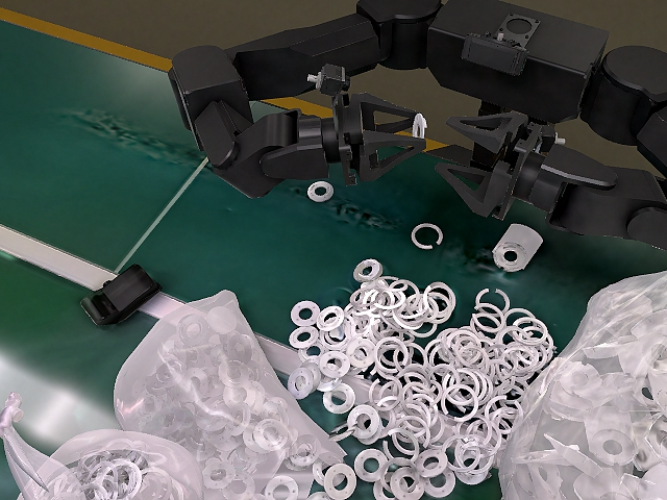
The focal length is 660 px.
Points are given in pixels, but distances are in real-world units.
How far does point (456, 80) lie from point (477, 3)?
0.414 ft

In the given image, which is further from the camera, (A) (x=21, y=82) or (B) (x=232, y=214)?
(A) (x=21, y=82)

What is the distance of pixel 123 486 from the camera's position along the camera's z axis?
0.81m

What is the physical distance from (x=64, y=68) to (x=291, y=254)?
71.8cm

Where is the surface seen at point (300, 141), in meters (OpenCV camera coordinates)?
(-0.038, -0.128, 0.783)

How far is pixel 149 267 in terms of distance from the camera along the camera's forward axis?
1120mm

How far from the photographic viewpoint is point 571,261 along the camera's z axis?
3.469ft

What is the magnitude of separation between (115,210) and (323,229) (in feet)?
1.24

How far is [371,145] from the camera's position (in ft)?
2.51

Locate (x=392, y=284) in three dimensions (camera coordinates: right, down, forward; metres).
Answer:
(0.091, 0.054, 1.027)

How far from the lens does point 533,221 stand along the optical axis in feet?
3.64

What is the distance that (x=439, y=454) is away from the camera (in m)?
0.89

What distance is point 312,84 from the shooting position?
108.4cm

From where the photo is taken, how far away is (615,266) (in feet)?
3.43

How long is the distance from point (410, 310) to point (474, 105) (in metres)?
1.53

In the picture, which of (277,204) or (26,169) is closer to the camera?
(277,204)

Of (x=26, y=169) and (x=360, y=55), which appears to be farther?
(x=26, y=169)
